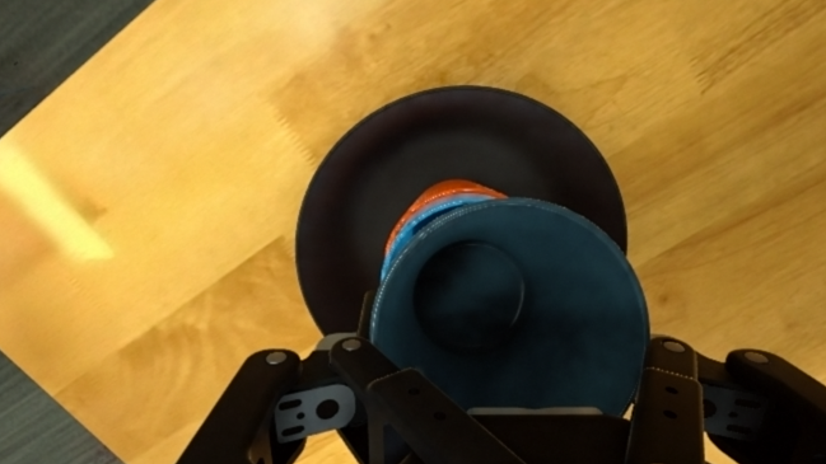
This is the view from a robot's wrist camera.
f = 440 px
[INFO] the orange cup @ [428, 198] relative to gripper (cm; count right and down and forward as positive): [-1.8, -3.5, 3.7]
